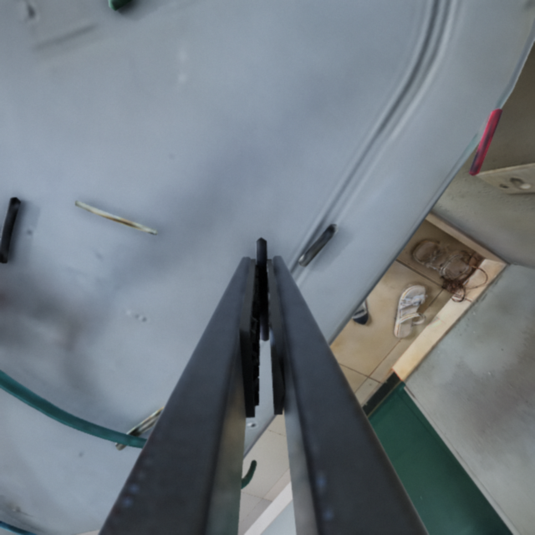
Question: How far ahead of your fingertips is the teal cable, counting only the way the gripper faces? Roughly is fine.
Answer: 0.02m

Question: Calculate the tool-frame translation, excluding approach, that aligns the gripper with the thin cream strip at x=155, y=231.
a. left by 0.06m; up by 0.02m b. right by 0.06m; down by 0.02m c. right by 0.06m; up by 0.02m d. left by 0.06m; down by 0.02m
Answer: a

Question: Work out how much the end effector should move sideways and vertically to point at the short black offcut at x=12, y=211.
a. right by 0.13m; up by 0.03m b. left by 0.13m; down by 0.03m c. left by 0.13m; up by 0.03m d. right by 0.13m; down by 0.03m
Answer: c

